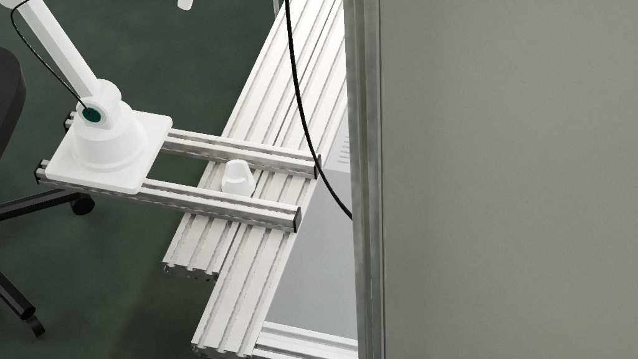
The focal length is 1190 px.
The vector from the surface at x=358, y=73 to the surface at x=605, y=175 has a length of 0.26 m.
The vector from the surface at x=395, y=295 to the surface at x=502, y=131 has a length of 0.31 m.
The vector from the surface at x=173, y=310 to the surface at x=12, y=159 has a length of 0.67 m.
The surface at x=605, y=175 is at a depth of 1.16 m.
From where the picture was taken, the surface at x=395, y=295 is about 1.39 m away.
